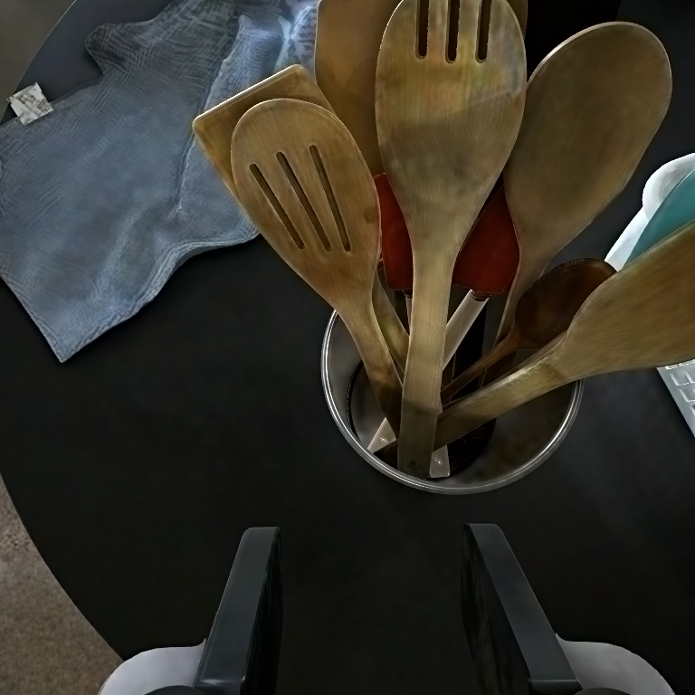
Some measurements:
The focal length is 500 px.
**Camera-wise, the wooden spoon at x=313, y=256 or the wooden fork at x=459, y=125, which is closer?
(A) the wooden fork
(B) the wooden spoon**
(A) the wooden fork

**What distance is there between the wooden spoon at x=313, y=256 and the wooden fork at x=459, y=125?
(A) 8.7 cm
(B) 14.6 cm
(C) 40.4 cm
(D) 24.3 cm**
(A) 8.7 cm

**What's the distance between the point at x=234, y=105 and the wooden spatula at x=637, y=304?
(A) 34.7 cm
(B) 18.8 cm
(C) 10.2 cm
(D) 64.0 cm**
(B) 18.8 cm

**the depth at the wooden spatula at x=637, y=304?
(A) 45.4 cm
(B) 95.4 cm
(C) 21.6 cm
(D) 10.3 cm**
(C) 21.6 cm

